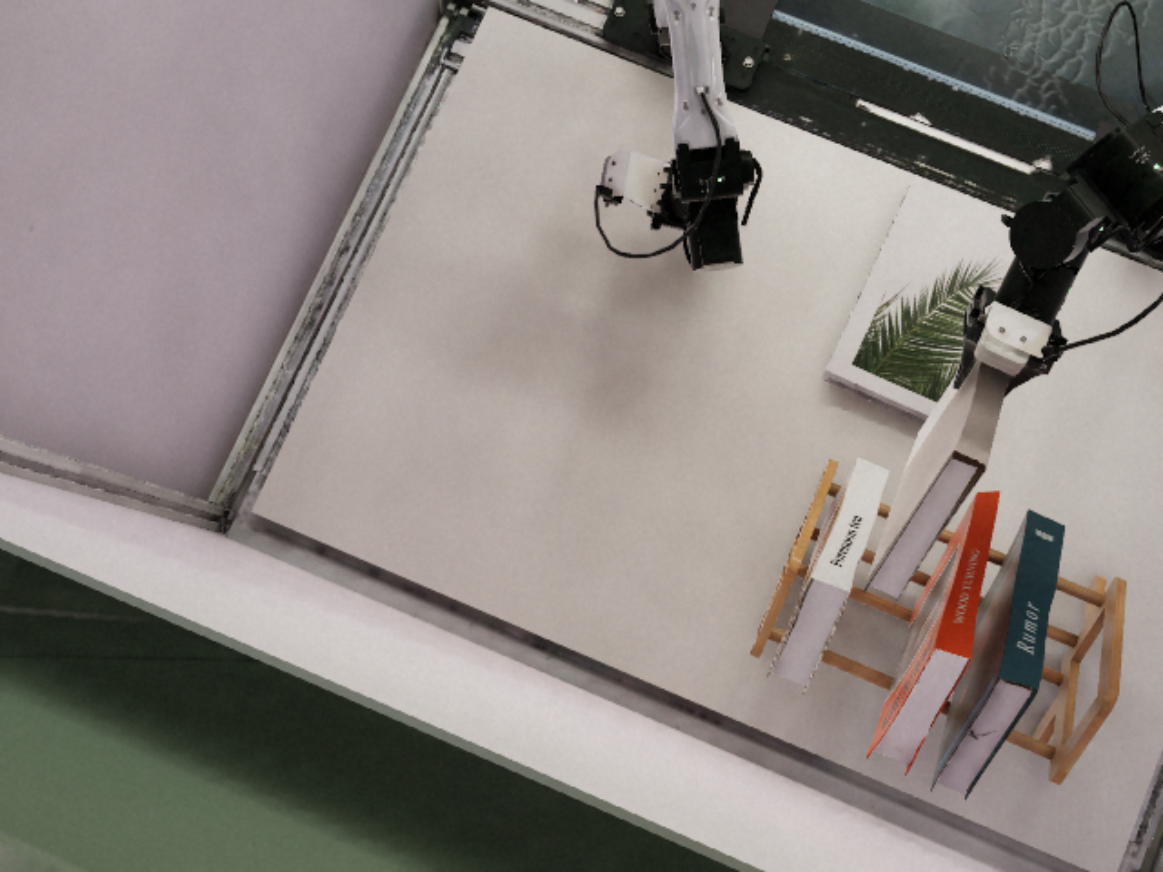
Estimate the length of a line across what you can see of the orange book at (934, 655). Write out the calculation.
Real size ≈ 30.4 cm
Edges: (901, 761), (987, 492)
Size in pixels = √((987 − 901)² + (761 − 492)²) = 282 px
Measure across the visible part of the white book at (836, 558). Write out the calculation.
Real size ≈ 25.6 cm
Edges: (791, 681), (871, 463)
Size in pixels = √((871 − 791)² + (681 − 463)²) = 232 px
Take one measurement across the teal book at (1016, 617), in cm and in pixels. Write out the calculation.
Real size ≈ 31.1 cm
Edges: (965, 797), (1046, 517)
Size in pixels = √((1046 − 965)² + (797 − 517)²) = 291 px
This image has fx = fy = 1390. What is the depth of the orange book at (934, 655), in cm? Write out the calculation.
Distance from the camera = focal length × real size / size in pixels = 1390 × 30.4 / 282 = 149.8 cm
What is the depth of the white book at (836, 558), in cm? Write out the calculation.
Distance from the camera = focal length × real size / size in pixels = 1390 × 25.6 / 232 = 153.4 cm
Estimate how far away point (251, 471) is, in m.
1.738
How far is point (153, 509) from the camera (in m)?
1.496
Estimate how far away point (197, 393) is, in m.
1.583
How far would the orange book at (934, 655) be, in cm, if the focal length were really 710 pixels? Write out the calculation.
Distance from the camera = focal length × real size / size in pixels = 710 × 30.4 / 282 = 76.5 cm
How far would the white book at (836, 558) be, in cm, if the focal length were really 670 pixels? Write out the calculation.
Distance from the camera = focal length × real size / size in pixels = 670 × 25.6 / 232 = 73.9 cm
